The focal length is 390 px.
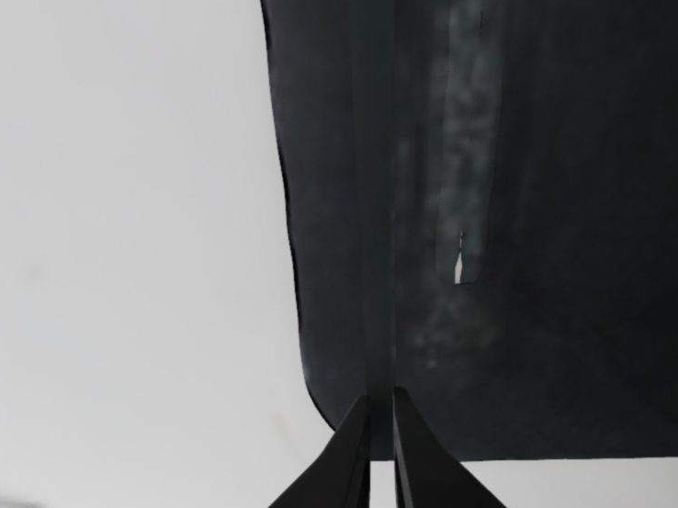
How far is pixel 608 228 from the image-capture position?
119mm

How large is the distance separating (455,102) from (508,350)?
9.0 cm

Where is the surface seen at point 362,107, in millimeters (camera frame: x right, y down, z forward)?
(5, -28, 78)

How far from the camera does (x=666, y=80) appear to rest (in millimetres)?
103

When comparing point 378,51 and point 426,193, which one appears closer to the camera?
point 378,51

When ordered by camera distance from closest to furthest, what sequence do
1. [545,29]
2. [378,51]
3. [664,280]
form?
1. [378,51]
2. [545,29]
3. [664,280]

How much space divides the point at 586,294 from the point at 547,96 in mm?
69

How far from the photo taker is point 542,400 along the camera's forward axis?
5.76 inches

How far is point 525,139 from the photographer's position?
0.112m

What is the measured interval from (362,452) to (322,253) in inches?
2.60

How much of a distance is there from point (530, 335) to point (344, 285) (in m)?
0.072

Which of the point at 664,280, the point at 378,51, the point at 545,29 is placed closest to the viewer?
the point at 378,51

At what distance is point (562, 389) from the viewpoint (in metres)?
0.144

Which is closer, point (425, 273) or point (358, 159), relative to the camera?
point (358, 159)

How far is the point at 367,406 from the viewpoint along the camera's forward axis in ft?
0.319

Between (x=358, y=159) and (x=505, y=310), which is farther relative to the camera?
(x=505, y=310)

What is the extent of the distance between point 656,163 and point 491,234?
0.053 m

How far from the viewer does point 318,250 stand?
0.427 ft

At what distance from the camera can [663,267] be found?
0.401 ft

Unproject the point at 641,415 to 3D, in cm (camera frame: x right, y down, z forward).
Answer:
(12.7, 6.8, 14.6)

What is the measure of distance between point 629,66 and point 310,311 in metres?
0.121

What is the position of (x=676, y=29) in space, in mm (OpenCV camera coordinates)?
(91, -60, 99)

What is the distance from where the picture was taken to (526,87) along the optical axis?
0.352 ft
